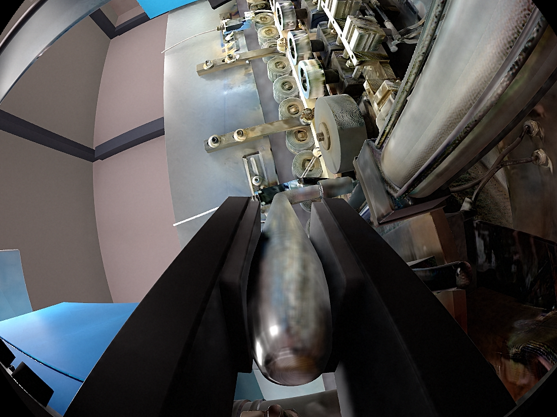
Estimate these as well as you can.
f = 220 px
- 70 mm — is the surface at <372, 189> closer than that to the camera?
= No.
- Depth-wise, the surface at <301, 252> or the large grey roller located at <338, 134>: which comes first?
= surface at <301, 252>
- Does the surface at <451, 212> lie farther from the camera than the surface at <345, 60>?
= No.
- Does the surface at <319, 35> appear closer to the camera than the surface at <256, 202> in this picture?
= No.
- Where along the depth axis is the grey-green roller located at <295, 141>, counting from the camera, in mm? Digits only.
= 421
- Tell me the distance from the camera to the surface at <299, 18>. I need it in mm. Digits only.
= 372
